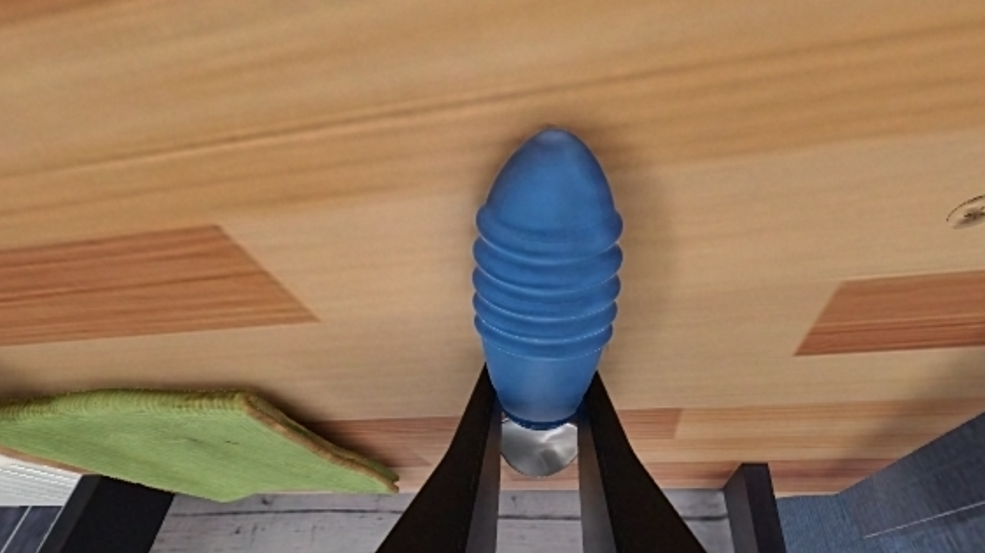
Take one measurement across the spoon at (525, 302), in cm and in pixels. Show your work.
True span: about 2.3 cm
Edges: (472, 302), (615, 302)
Apparent span = 615 - 472 = 143 px
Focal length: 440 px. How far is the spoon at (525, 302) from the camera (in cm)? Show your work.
Distance from the camera = focal length * true span / apparent span = 440 * 2.3 / 143 = 7.1 cm
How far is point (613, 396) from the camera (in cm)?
13.0
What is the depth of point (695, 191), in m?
0.066
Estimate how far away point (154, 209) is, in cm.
7.2
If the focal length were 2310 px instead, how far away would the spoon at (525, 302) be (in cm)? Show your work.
Distance from the camera = focal length * true span / apparent span = 2310 * 2.3 / 143 = 37.2 cm
